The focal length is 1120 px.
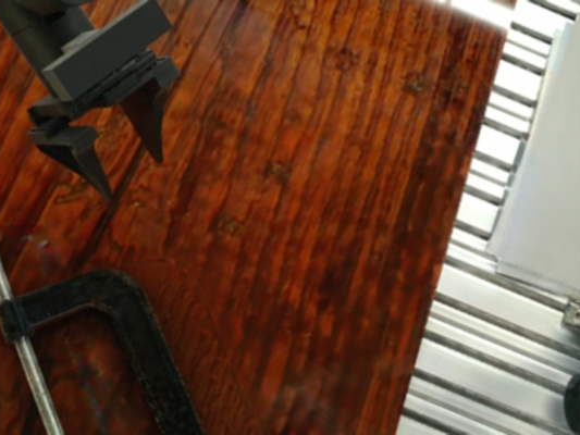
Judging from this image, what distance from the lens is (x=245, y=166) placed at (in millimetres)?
1113

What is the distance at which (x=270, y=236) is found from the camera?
1095 mm

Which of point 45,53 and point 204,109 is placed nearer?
point 45,53

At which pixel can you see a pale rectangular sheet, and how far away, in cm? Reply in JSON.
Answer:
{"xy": [546, 285], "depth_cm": 112.3}

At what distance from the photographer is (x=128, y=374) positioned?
103.3 cm

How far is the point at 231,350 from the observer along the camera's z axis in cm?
105.5

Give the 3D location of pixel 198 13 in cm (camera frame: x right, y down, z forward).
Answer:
(-9.5, -21.1, 115.5)

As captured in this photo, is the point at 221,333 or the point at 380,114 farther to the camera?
the point at 380,114

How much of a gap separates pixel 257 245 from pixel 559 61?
0.394 meters

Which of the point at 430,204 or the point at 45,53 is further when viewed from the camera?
the point at 430,204

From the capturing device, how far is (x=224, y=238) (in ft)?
3.566

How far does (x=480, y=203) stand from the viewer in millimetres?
1142

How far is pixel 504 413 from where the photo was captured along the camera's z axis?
1091 millimetres

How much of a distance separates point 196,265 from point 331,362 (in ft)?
0.523

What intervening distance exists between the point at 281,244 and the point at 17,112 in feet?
0.946

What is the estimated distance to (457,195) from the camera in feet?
3.739

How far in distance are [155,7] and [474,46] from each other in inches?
20.18

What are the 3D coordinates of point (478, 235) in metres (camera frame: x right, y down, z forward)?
(0.193, 0.018, 1.144)
